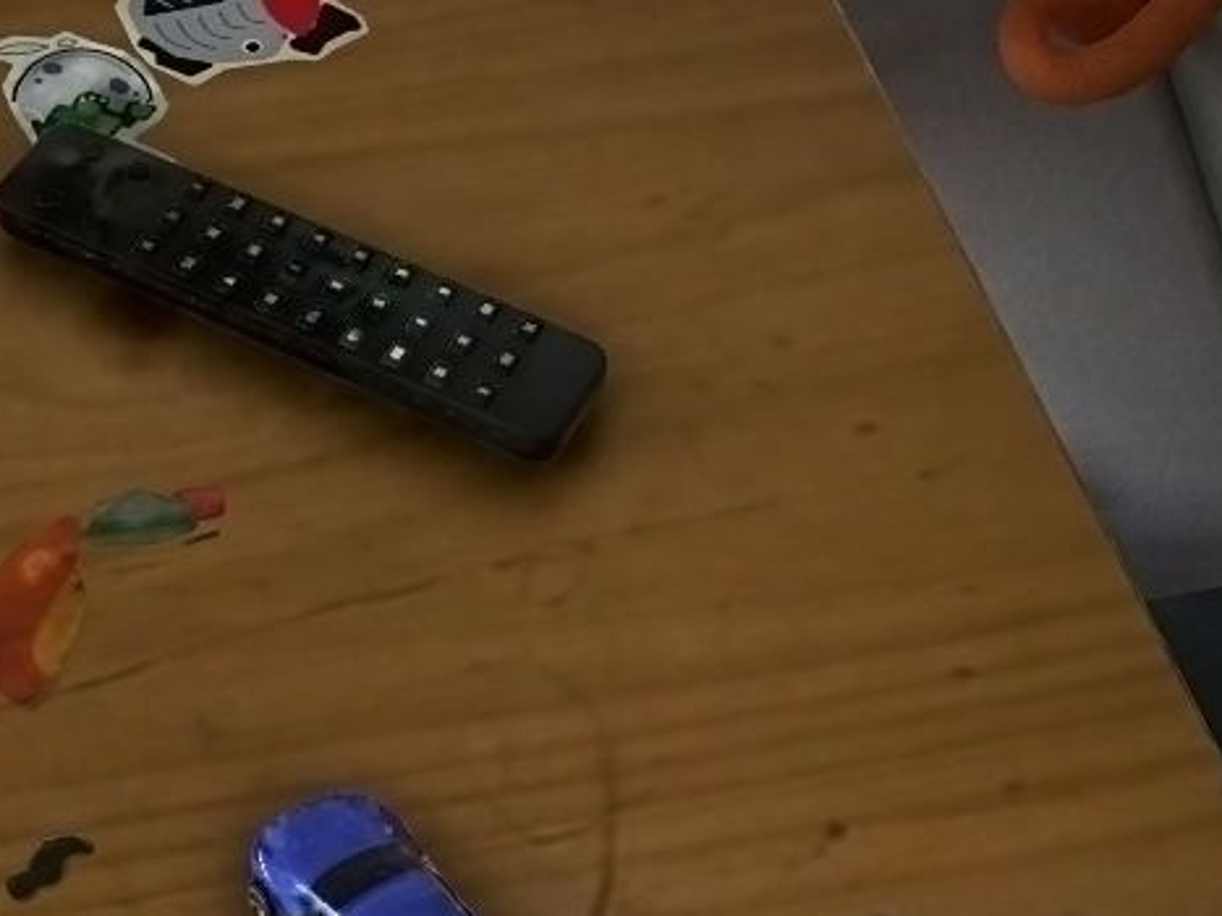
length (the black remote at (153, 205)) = 15.6 cm
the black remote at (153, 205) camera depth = 72.3 cm
